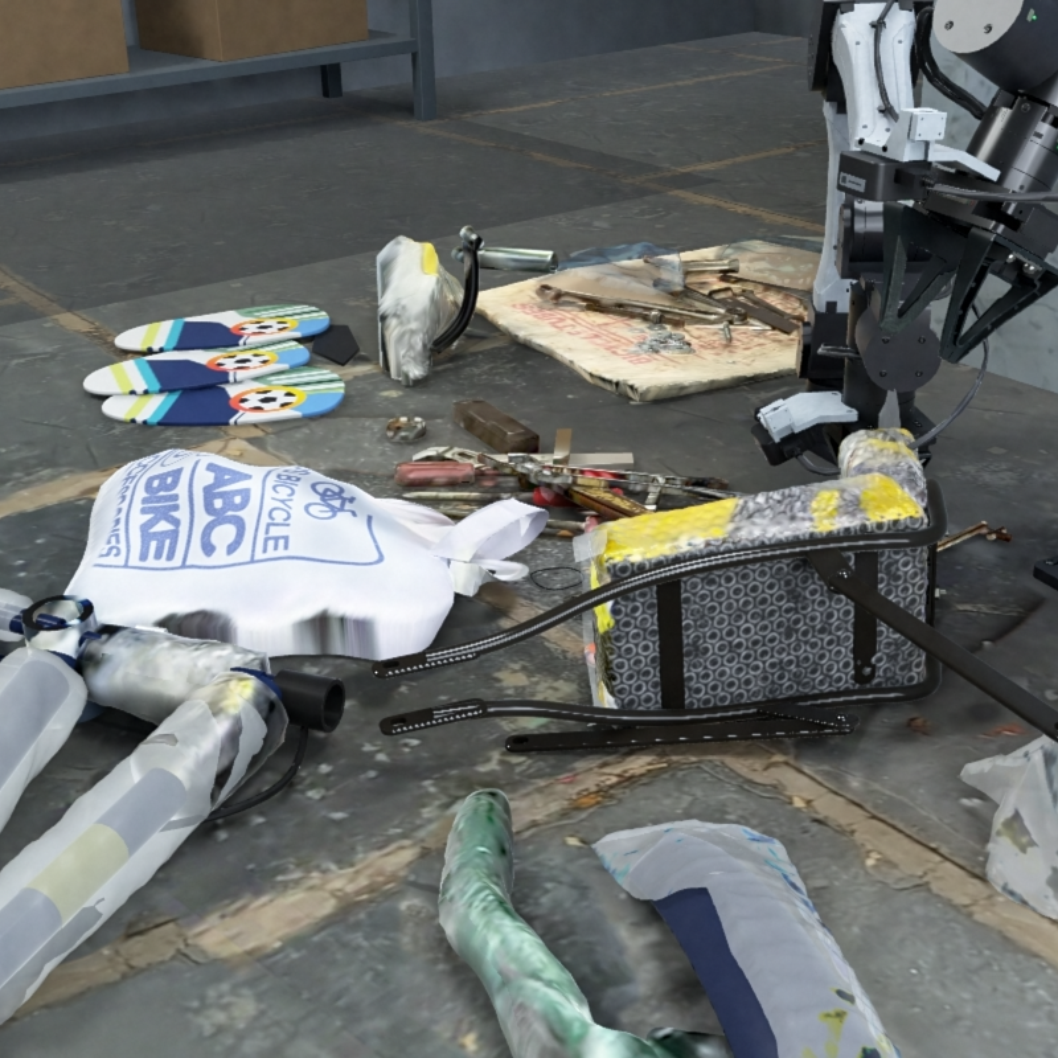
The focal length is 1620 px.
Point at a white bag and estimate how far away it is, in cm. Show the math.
Pixel: (173, 546)
Edges: (88, 532), (477, 590)
Apparent span = sqrt((477 - 88)**2 + (590 - 532)**2) = 393 px
Physical span ~ 31.5 cm
Depth = focal length * physical span / apparent span = 1620 * 31.5 / 393 = 129.8 cm
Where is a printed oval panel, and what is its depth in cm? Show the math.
Pixel: (241, 366)
Edges: (83, 382), (309, 354)
Apparent span = sqrt((309 - 83)**2 + (382 - 354)**2) = 228 px
Physical span ~ 26.3 cm
Depth = focal length * physical span / apparent span = 1620 * 26.3 / 228 = 186.9 cm
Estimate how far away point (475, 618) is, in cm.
130.4
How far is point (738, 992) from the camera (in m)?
0.803
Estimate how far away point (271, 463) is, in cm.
163.2
